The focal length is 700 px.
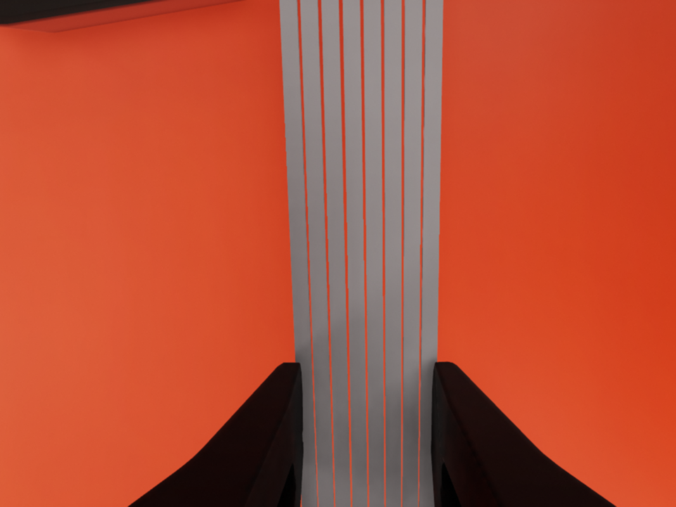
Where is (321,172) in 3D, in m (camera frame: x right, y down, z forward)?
(-0.002, -0.012, 0.101)

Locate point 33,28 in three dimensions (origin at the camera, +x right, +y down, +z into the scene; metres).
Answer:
(-0.062, -0.046, 0.146)

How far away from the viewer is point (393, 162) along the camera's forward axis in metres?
0.101

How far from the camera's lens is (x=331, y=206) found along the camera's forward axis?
0.102m

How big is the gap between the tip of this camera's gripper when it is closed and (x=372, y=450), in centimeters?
0.9

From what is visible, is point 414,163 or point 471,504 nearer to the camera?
point 471,504

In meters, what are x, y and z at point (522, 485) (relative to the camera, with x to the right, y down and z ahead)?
(0.017, 0.021, 0.064)

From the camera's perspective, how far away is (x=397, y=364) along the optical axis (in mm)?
106

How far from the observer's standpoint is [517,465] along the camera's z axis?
2.69 inches

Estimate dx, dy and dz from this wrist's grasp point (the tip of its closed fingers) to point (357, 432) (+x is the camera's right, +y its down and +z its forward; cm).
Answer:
(-0.1, 0.6, 0.0)

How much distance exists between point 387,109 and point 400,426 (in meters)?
0.047

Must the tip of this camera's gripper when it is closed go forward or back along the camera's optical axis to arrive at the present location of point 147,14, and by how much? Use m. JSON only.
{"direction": "forward", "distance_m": 0.046}

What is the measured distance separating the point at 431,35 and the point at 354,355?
0.156ft

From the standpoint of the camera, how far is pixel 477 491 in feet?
0.231

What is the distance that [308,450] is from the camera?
10.8cm

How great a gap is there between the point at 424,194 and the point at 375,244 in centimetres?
1.0

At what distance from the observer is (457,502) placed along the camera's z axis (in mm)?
93

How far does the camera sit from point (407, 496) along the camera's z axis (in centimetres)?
10.9

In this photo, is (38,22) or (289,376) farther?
(38,22)

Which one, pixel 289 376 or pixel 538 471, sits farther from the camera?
pixel 289 376

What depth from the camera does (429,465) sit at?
10.8 centimetres

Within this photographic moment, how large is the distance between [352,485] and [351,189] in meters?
0.046

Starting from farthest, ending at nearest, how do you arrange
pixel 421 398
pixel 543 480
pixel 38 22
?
pixel 38 22 → pixel 421 398 → pixel 543 480

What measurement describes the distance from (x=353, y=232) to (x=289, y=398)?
27 millimetres

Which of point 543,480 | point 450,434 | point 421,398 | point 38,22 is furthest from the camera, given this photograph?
point 38,22

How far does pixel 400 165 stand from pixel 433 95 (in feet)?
0.036

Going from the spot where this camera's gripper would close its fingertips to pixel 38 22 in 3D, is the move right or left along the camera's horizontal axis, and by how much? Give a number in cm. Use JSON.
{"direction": "left", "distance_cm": 6.2}
